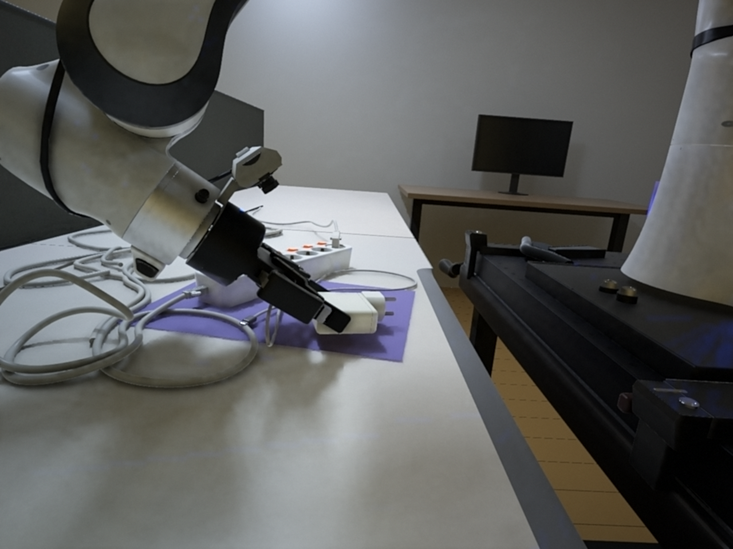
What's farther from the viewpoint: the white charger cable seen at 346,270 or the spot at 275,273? the white charger cable seen at 346,270
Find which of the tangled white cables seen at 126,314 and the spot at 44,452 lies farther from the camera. the tangled white cables seen at 126,314
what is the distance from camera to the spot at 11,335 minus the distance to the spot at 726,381 6.3in
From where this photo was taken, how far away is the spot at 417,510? 10.5in
